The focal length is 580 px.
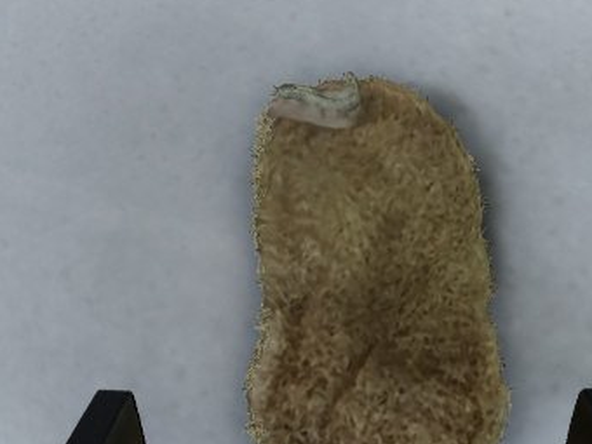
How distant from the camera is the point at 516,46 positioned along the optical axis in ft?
0.633

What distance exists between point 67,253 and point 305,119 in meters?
0.099

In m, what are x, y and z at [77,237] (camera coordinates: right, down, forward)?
(-0.078, 0.005, 0.197)

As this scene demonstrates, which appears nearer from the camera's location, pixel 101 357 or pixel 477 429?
pixel 477 429

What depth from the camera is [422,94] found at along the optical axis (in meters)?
0.193

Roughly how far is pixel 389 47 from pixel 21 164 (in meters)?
0.145

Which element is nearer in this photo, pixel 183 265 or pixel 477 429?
pixel 477 429

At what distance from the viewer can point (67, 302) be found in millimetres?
192

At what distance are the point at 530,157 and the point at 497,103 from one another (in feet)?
0.073

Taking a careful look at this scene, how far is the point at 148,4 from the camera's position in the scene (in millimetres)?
216

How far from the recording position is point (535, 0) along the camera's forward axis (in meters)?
0.196

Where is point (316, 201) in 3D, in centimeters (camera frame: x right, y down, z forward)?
(0.6, -0.6, 16.9)

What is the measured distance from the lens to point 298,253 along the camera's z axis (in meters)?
0.170

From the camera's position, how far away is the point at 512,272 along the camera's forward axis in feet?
0.575

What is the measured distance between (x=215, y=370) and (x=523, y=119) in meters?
0.133

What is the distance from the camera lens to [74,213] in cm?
19.9

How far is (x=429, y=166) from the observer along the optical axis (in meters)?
0.166

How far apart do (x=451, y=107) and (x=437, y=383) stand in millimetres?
93

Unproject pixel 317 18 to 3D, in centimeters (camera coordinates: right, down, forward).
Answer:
(0.7, -7.5, 20.5)

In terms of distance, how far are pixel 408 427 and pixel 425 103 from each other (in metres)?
0.097
